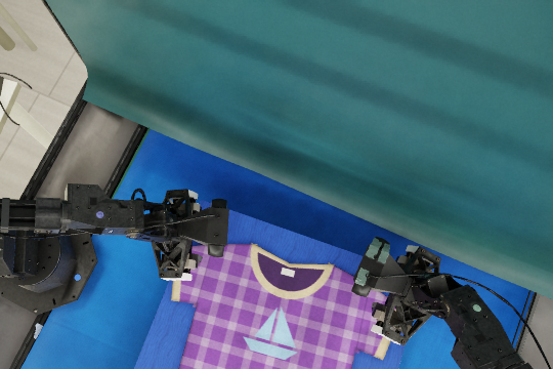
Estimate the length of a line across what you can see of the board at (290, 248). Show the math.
Physical size ≈ 5.7 cm
Edge pixels: (286, 261), (296, 232)
Apparent size = √((296 - 286)² + (261 - 232)²) = 31 px
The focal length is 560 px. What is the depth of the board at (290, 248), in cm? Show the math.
Depth = focal length · physical size / apparent size = 560 · 5.7 / 31 = 103.0 cm
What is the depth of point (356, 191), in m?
1.13
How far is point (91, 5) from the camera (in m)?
0.92
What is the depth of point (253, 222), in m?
1.07
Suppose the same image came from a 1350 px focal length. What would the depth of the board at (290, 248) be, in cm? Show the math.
Depth = focal length · physical size / apparent size = 1350 · 5.7 / 31 = 248.2 cm
